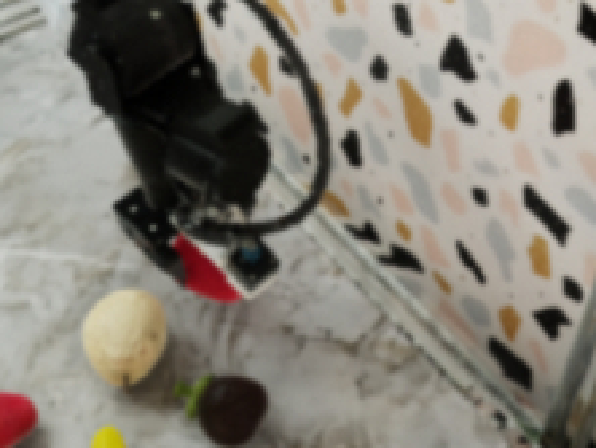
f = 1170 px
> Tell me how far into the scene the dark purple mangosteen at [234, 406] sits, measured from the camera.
Roughly 0.929 m.
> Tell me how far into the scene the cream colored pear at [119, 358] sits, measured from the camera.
Roughly 0.967 m.
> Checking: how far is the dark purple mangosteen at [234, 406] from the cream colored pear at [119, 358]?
Roughly 0.109 m.
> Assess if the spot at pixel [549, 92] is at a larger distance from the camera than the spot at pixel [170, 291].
No.
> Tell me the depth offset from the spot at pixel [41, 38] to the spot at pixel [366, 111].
Roughly -0.219 m.
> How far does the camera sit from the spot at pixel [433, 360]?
Roughly 1.053 m.
